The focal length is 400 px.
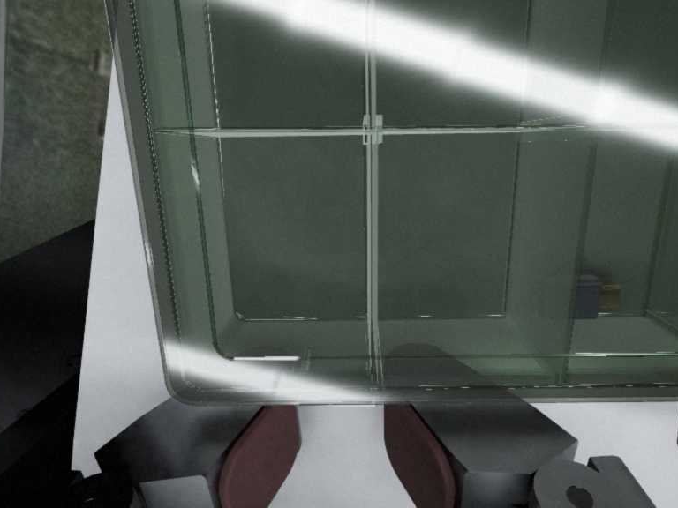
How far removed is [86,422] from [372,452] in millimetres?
110

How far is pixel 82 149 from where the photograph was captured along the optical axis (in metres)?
0.82

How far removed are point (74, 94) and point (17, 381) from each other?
0.52 metres

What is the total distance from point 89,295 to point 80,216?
0.85m

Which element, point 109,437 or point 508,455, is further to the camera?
point 109,437

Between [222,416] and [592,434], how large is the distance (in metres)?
0.14

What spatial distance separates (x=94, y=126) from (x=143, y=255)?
82.3 centimetres

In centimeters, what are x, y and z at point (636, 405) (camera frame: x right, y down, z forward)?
(11.2, 5.7, 14.6)

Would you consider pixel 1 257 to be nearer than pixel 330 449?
No

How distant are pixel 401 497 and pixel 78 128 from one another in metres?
0.91

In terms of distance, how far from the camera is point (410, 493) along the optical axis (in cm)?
11.4

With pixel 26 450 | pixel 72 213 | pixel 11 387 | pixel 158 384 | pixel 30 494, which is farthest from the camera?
pixel 72 213

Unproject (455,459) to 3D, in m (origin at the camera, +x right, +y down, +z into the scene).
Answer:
(0.027, 0.047, 0.091)

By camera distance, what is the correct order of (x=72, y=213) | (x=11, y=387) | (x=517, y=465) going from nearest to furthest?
1. (x=517, y=465)
2. (x=11, y=387)
3. (x=72, y=213)

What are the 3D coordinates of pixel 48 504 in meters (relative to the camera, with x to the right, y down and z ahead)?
(-0.060, 0.052, 0.087)

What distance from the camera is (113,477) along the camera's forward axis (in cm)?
9.2

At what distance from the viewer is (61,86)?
79.3 centimetres

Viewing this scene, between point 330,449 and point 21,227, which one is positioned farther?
point 21,227

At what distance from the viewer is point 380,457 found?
157 mm

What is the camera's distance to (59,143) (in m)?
0.82

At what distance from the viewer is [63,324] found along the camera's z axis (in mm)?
633

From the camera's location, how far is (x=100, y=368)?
151 mm

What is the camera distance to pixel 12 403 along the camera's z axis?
2.210 ft
